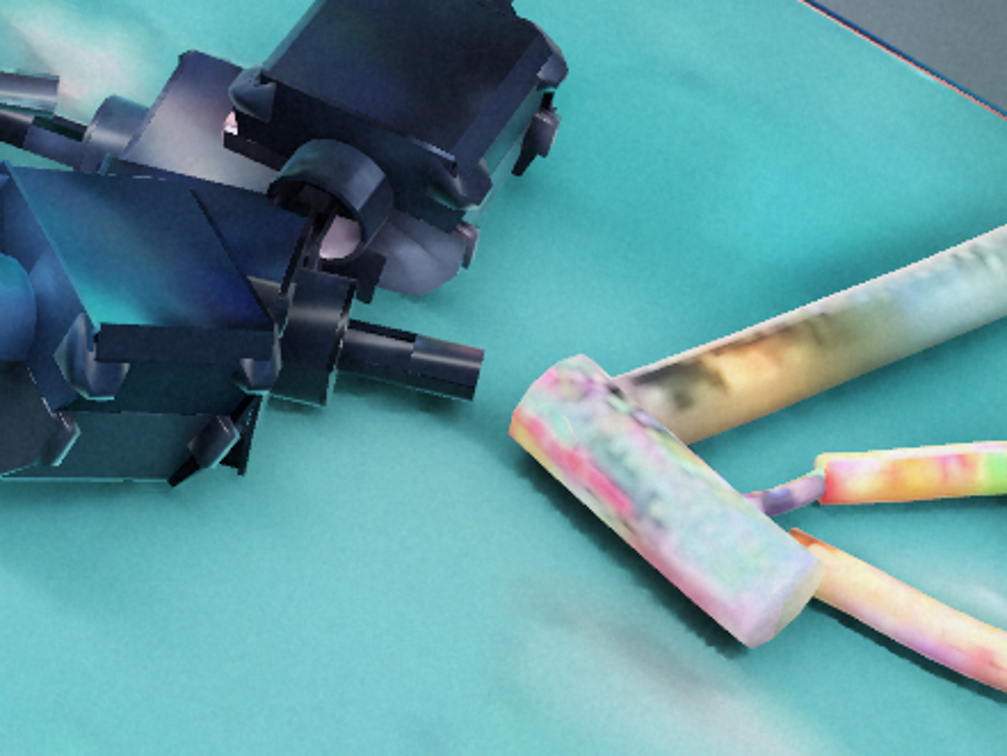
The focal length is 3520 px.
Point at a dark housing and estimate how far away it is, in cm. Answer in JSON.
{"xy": [133, 304], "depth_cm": 80.0}
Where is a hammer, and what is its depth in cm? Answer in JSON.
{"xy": [674, 526], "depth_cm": 82.8}
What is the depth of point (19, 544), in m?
0.834
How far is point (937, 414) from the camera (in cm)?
89.2
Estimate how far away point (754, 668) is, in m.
0.832
